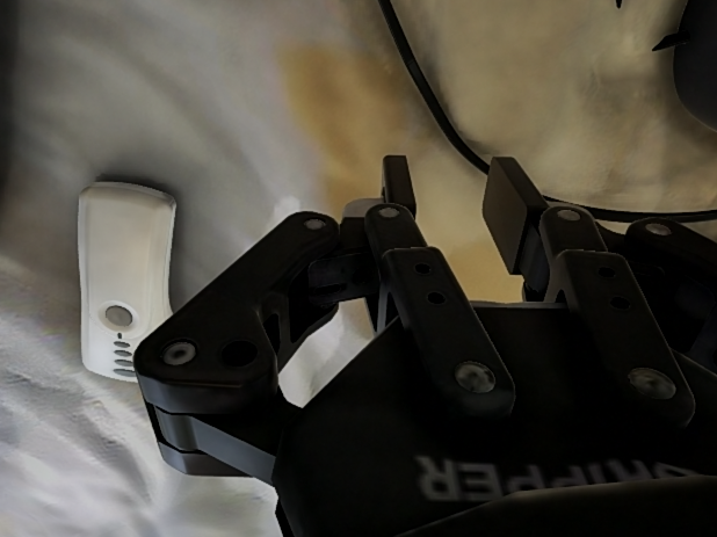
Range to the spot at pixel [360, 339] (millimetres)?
311
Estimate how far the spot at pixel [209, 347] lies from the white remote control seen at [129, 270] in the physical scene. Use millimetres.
196
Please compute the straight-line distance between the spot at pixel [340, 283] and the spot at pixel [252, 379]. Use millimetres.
47
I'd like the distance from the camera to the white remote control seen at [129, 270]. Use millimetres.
253
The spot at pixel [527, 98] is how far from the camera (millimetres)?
226
